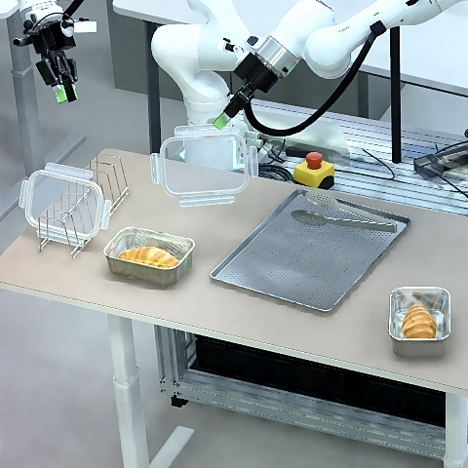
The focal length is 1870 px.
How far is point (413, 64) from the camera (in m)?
4.915
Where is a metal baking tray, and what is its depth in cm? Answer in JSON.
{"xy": [286, 210], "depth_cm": 438.7}
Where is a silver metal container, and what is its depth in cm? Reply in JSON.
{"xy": [144, 272], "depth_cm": 414.5}
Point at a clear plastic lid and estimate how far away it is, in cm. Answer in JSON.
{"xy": [44, 189], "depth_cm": 428.4}
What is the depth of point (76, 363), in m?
5.292
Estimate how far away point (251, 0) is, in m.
5.246
